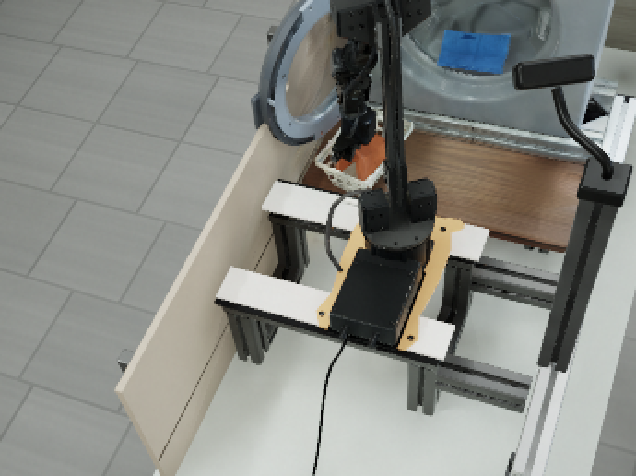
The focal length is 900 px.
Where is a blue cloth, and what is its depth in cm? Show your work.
Position in the image: (471, 47)
Endpoints: (440, 47), (508, 55)
Size in the image = √((508 - 440)² + (55 - 47)²) = 68 px
Real size ≈ 10.6 cm
Distance from the camera = focal length · real size / size in the image = 900 · 10.6 / 68 = 140.3 cm
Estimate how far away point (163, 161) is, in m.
2.753
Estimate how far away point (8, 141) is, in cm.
289.0
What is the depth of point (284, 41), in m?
1.202
